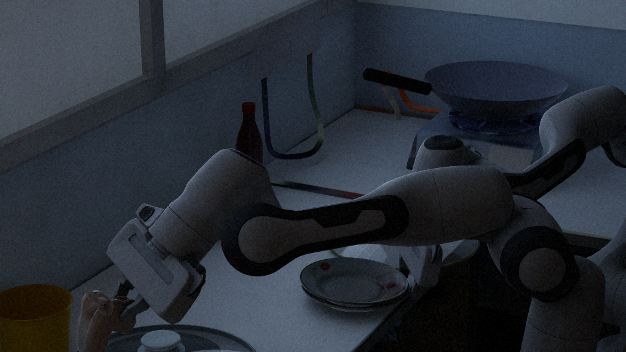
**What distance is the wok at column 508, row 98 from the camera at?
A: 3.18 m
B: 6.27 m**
A

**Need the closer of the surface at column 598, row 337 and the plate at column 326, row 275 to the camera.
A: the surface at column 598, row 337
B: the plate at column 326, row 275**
A

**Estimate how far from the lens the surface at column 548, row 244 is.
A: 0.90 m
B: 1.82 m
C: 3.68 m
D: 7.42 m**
B

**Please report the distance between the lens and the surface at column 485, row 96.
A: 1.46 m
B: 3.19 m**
B

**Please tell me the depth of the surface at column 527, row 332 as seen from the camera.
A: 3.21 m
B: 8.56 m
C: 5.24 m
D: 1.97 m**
D

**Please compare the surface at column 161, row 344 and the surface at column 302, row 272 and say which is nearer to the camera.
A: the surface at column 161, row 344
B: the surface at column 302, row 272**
A

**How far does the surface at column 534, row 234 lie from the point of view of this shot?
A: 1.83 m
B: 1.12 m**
A

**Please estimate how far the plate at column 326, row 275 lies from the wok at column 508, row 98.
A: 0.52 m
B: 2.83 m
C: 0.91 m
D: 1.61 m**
C

